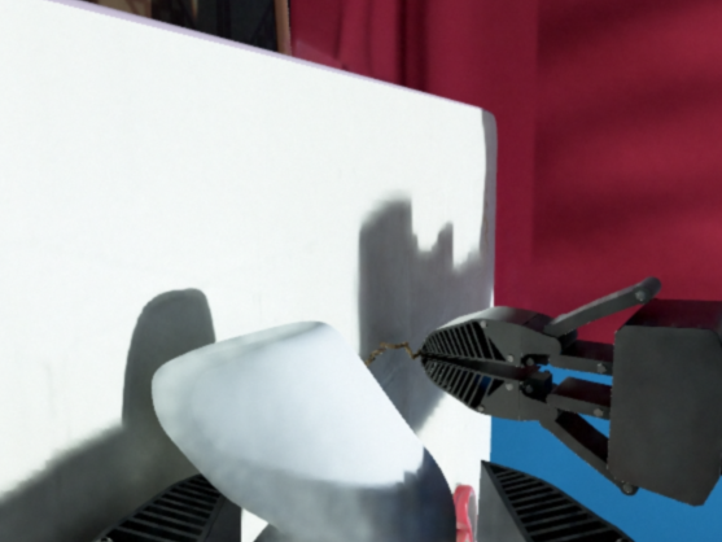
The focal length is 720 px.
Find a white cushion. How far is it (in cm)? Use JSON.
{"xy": [323, 475], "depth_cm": 15.9}
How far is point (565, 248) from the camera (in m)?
1.01
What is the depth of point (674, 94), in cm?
92.3
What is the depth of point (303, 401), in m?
0.16
